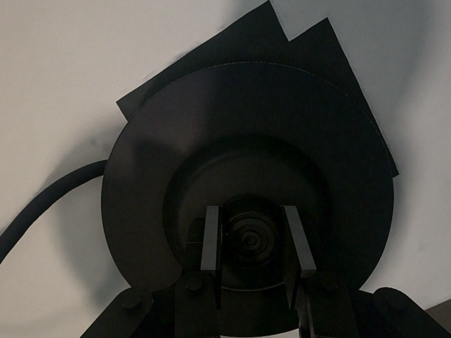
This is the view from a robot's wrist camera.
the black power cord offset from gripper (L/R):
3.8 in left
